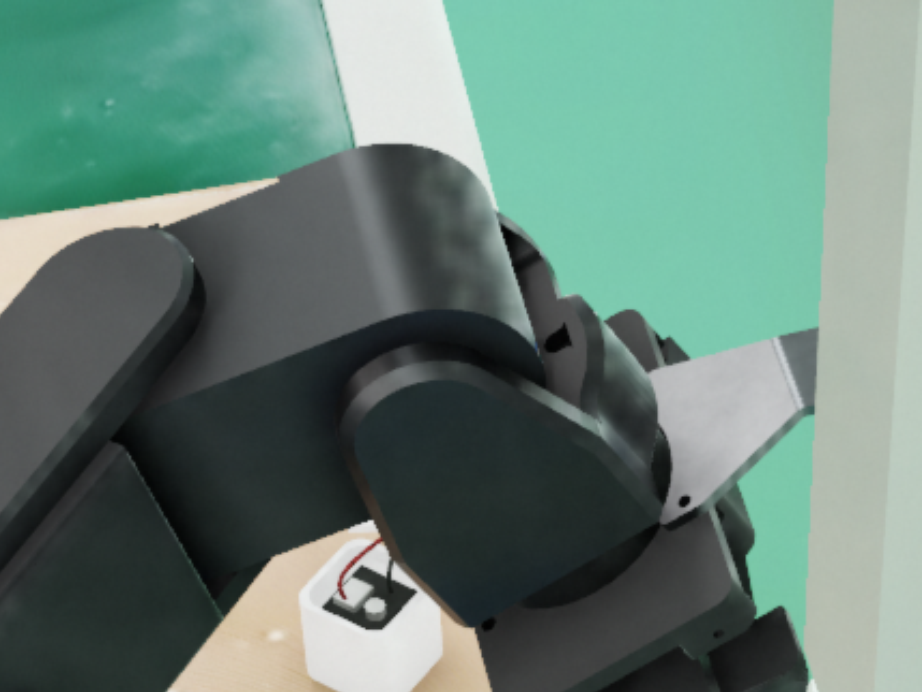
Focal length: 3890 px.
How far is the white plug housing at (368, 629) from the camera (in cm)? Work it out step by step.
True size ~ 4.3 cm
Endpoints: (313, 578), (420, 677)
Size in the image = sqrt((420 - 313)**2 + (677 - 578)**2) = 146 px
Distance = focal length * true size / size in the image = 3890 * 4.3 / 146 = 114.6 cm
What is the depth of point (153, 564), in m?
0.859
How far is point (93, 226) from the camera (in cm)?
126.5
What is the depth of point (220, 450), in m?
0.863
